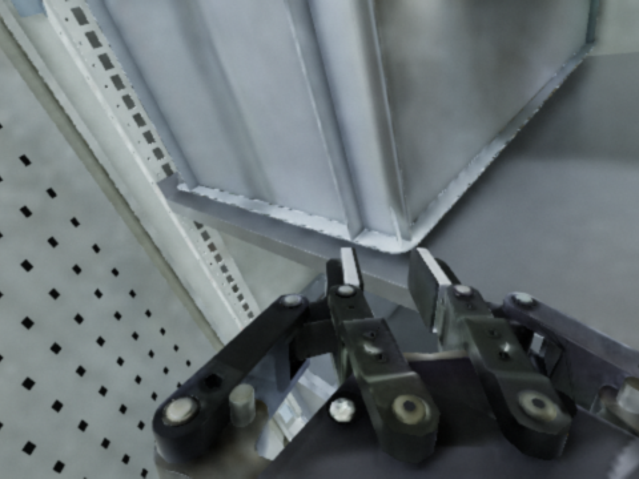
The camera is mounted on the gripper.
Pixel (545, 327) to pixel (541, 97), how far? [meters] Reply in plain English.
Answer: Pixel (545, 327) and pixel (541, 97) are 0.441 m apart.
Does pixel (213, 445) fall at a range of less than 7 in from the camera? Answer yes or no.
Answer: Yes.
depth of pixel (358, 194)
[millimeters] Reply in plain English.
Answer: The z-distance from the camera to pixel (358, 194) is 288 mm.
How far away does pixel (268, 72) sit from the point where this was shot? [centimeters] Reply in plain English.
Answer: Relative to the camera, pixel (268, 72) sits at a depth of 27.7 cm.
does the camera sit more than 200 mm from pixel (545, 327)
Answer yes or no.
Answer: No.
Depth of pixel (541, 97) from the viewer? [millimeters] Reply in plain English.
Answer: The camera sees pixel (541, 97) at a depth of 435 mm.
